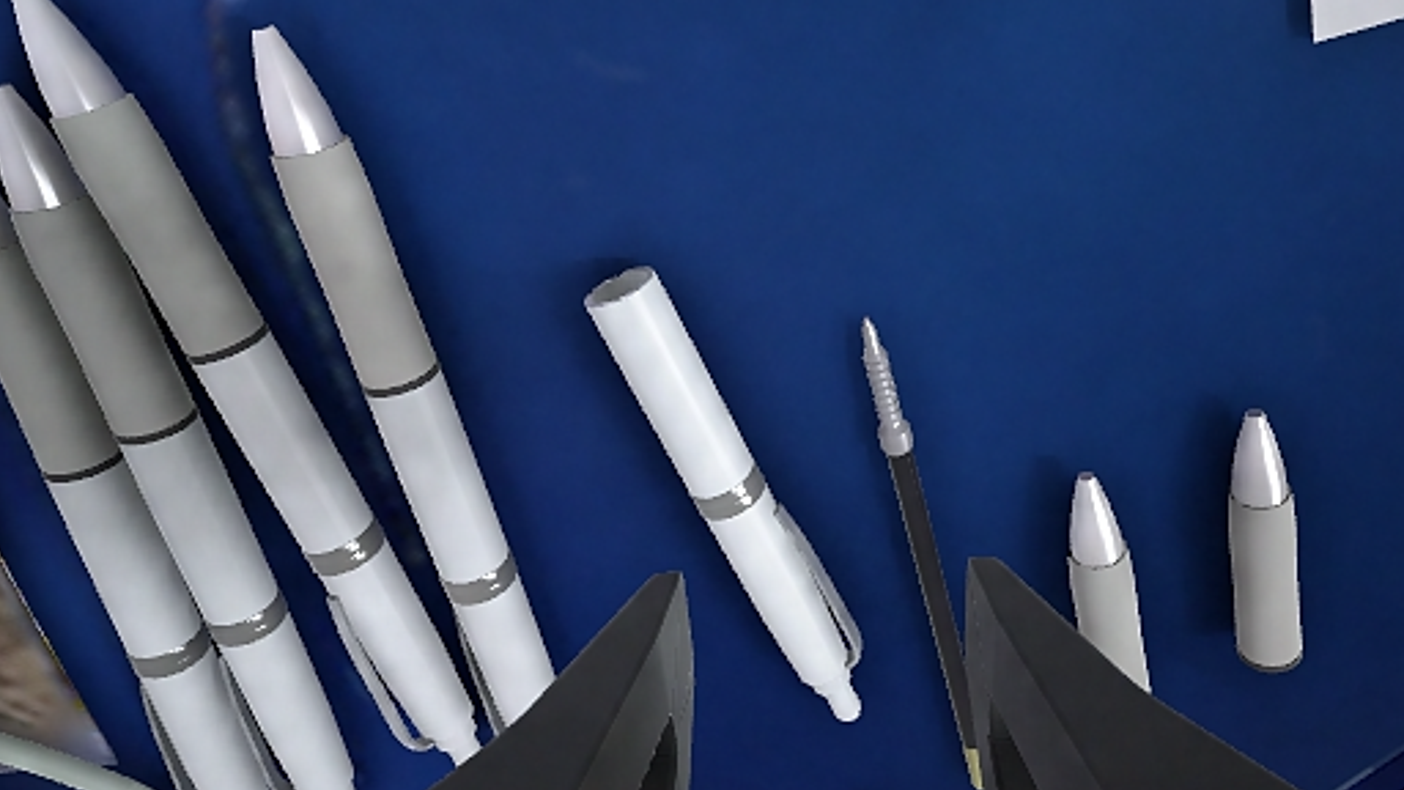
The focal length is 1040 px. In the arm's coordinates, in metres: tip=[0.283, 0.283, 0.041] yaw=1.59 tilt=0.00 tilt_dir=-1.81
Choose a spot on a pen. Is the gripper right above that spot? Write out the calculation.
Pen: at (272, 426)
Spot straight below the gripper: (817, 341)
Offset right in the picture ≈ -0.083 m
Offset up in the picture ≈ -0.005 m
Picture right, in the arm's axes = (cos(yaw), sin(yaw)) = (cos(1.59), sin(1.59)) = (-0.019, 1.000)
Picture up, in the arm's axes = (-sin(yaw), cos(yaw)) = (-1.000, -0.019)
Move = offset right × picture right + offset up × picture up = -0.083 × (-0.019, 1.000) + (-0.005) × (-1.000, -0.019) = (0.007, -0.083) m
Target = tip + move = (0.283, 0.283) + (0.007, -0.083) = (0.290, 0.200) m
Length of the move = √(0.007² + (-0.083)²) = 0.083 m
Lined up (within 0.02 m)? 0.083 ≥ 0.02, so no
